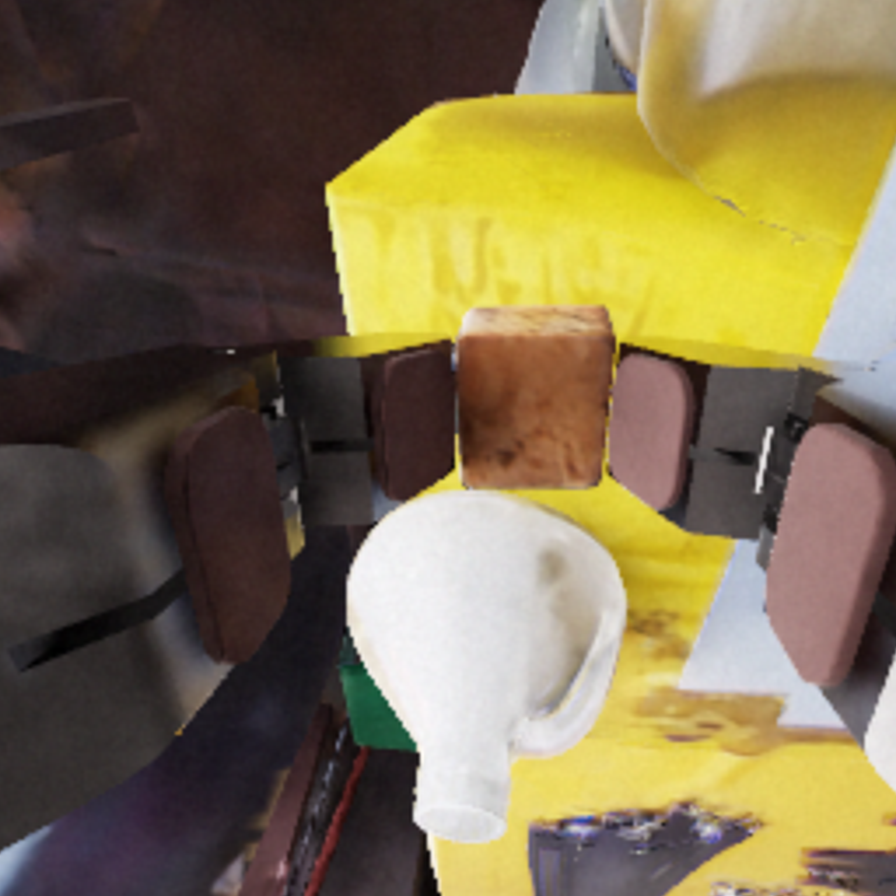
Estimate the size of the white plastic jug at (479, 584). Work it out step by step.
Physical span ≈ 13.5 cm
Opposite edges: (448, 490), (537, 758)
Span in pixels = √((537 − 448)² + (758 − 490)²) = 282 px
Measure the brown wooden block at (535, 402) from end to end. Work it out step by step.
Physical span ≈ 4.6 cm
Opposite edges: (535, 304), (535, 490)
Span in pixels = 490 − 304 = 186 px
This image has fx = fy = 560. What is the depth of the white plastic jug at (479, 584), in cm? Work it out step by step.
Depth = focal length × physical span ÷ span in pixels = 560 × 13.5 ÷ 282 = 26.8 cm
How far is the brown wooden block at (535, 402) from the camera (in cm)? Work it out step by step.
Depth = focal length × physical span ÷ span in pixels = 560 × 4.6 ÷ 186 = 13.8 cm
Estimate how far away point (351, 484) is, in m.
0.110
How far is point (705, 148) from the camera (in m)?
0.213
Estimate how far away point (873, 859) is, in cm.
61.5
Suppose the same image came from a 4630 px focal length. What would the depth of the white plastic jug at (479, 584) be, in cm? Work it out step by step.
Depth = focal length × physical span ÷ span in pixels = 4630 × 13.5 ÷ 282 = 221.6 cm
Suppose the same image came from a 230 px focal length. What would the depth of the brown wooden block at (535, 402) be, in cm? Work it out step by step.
Depth = focal length × physical span ÷ span in pixels = 230 × 4.6 ÷ 186 = 5.7 cm
